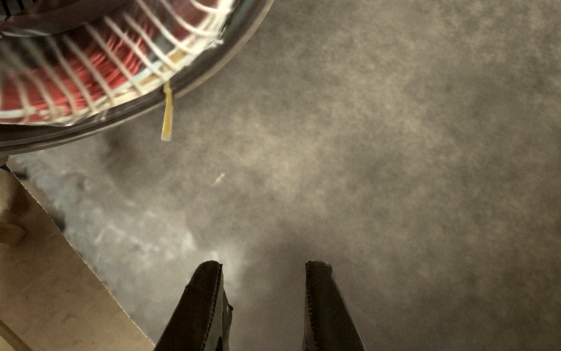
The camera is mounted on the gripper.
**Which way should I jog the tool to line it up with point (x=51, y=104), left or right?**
left

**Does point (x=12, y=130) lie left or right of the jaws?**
left

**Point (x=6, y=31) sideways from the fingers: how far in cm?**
left 13.6 cm

